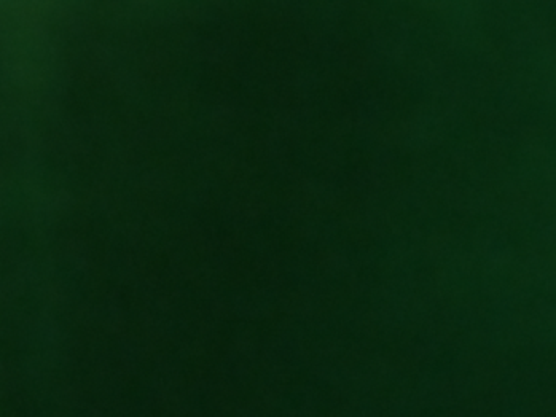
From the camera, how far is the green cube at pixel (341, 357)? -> The camera is 0.069 m from the green cube at pixel (341, 357).
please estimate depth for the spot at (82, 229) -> It's 0.073 m away.
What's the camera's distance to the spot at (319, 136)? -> I'd estimate 0.073 m.
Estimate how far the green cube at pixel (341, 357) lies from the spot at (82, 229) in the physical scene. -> Somewhere around 0.019 m.
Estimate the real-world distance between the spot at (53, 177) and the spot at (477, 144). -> roughly 0.028 m
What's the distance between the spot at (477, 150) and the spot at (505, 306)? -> It's about 0.010 m.
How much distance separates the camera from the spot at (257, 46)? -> The camera is 0.075 m from the spot at (257, 46).
